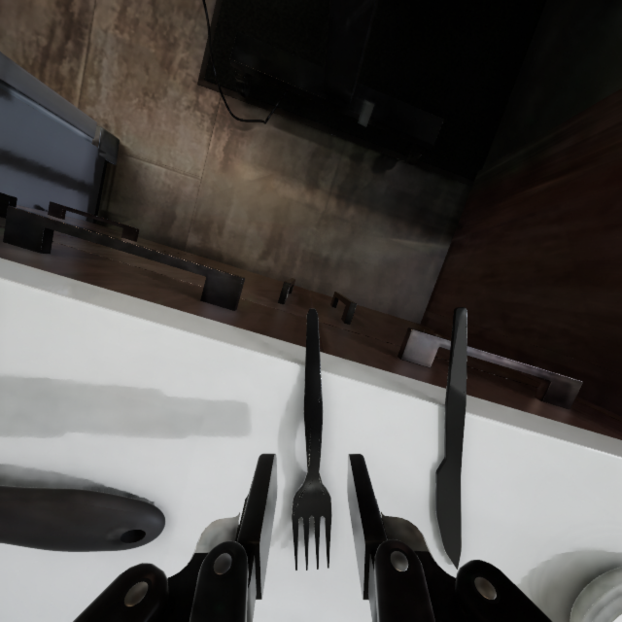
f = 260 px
Measured only along the gripper's pointing direction, how far away from the fingertips is the black knife at (451, 519), in inches?
1.3
What's the left-right separation from the fingertips to the black knife at (451, 519), in inches? Count right as positive.
3.3
Give the depth of the black fork at (315, 498) relative to the camera. Give it in inches.
5.9
Along the direction of approach, how far does point (261, 611) lie ahead of the tips, in inches?
1.3
Give me the side offset to point (177, 445), measured from the fingertips. Give it in inches. Positive means right.
-3.0
